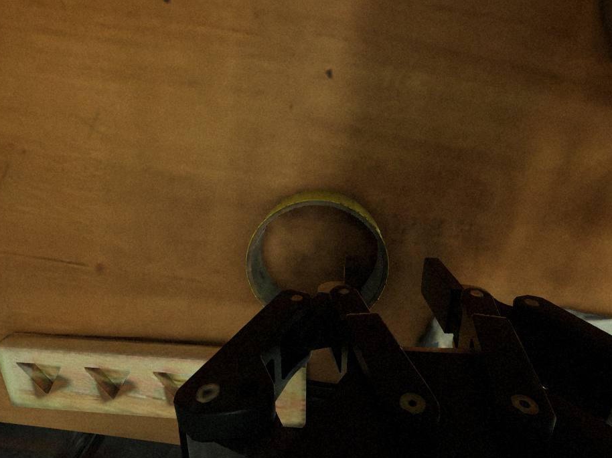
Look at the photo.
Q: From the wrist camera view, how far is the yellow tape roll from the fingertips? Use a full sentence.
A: Measured at the fingertips, my distance to the yellow tape roll is 1.9 in.
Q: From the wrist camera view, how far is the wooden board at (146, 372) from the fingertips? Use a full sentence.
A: Measured at the fingertips, my distance to the wooden board is 7.1 in.
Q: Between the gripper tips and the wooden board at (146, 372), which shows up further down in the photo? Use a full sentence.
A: In the photo, the wooden board at (146, 372) appears further down.
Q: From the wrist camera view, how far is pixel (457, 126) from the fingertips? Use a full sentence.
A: Measured at the fingertips, my distance to pixel (457, 126) is 3.6 in.
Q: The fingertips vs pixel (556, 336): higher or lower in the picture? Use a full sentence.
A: The fingertips are higher in the picture.
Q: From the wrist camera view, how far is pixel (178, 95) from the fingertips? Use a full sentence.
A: Measured at the fingertips, my distance to pixel (178, 95) is 6.1 in.
